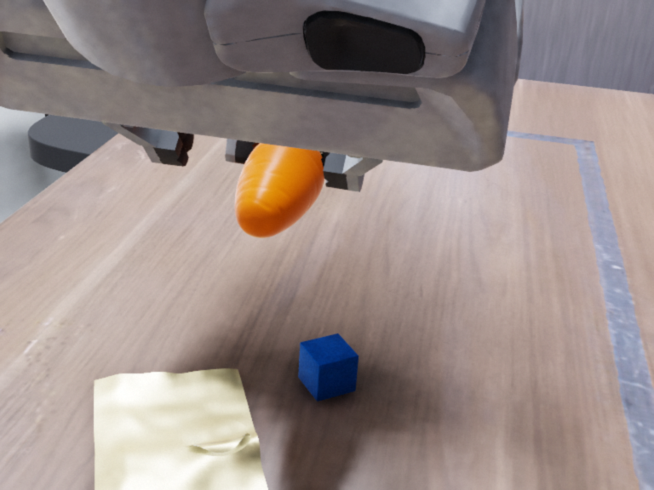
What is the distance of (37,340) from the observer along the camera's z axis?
1.682 feet

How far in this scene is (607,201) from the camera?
0.754m

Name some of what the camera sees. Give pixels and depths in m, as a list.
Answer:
- crinkled gold sheet (221, 434): 0.440 m
- blue block (325, 367): 0.466 m

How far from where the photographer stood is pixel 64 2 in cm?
21.4

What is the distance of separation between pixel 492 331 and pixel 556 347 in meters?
0.041

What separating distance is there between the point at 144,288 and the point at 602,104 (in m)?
0.664

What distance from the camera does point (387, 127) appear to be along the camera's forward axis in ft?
0.926

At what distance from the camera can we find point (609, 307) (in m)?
0.588

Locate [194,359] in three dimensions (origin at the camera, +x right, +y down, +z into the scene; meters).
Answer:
(-0.079, 0.068, 0.505)

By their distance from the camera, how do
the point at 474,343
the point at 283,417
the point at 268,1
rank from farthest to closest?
the point at 474,343, the point at 283,417, the point at 268,1

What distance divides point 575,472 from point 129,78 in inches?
12.43

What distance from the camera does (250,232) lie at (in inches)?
14.20

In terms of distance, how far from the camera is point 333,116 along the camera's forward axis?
28.4 cm

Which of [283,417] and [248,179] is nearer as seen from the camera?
[248,179]

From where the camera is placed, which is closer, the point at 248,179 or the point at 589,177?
the point at 248,179

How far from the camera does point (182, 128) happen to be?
1.022ft

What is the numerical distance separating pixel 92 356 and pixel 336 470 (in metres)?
0.168

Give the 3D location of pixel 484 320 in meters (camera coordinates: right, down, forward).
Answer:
(0.104, 0.050, 0.563)
